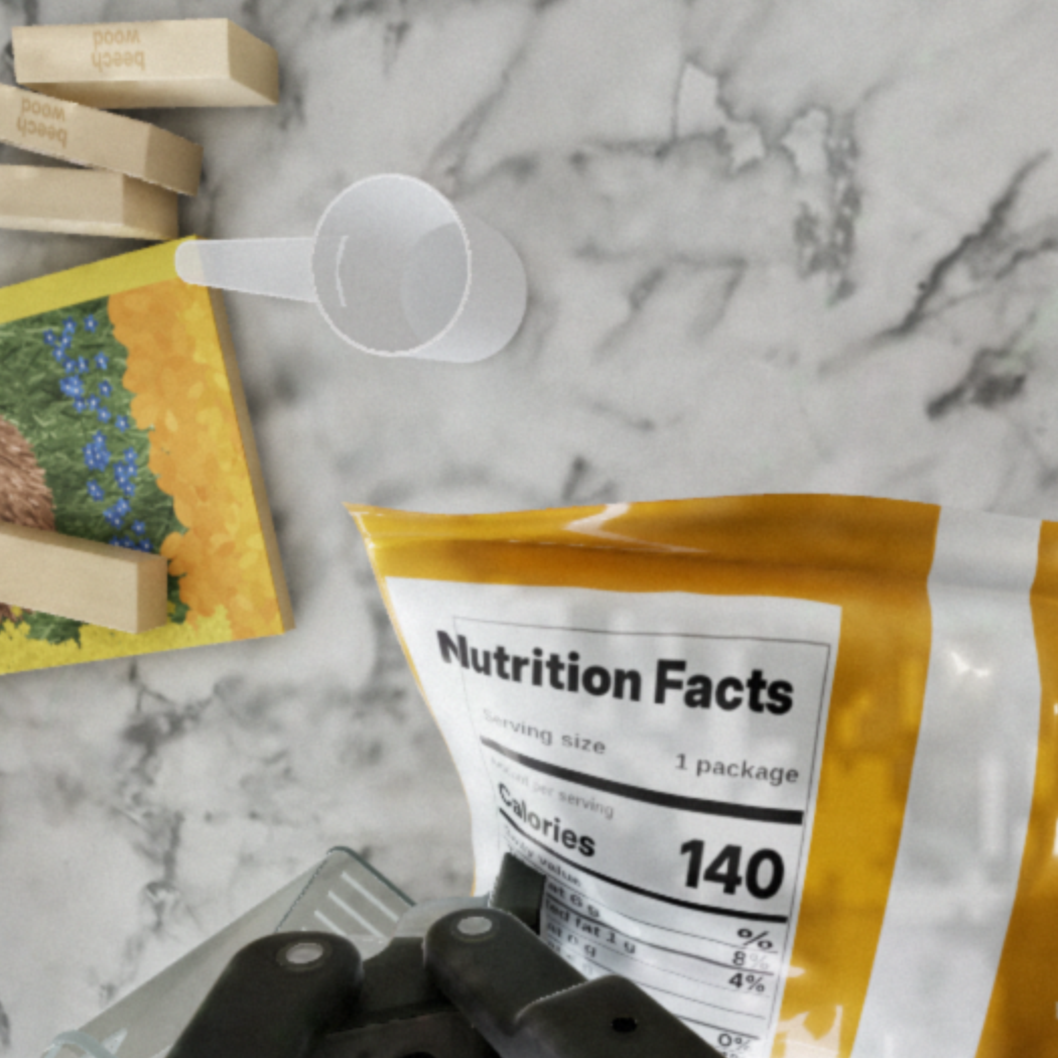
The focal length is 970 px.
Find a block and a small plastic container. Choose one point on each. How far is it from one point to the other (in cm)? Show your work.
Block: at (180, 166), depth ≈ 30.2 cm
Small plastic container: at (393, 279), depth ≈ 30.1 cm
Offset in the image plane ≈ 7.6 cm
Depth offset = 30.2 − 30.1 = 0.1 cm
Distance = √(offset in the image plane² + depth offset²) = √(7.6² + 0.1²) = 7.6 cm
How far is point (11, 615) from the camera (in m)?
0.358
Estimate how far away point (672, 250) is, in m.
0.284
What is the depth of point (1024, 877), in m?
0.112
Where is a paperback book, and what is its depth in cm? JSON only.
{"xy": [59, 442], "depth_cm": 33.7}
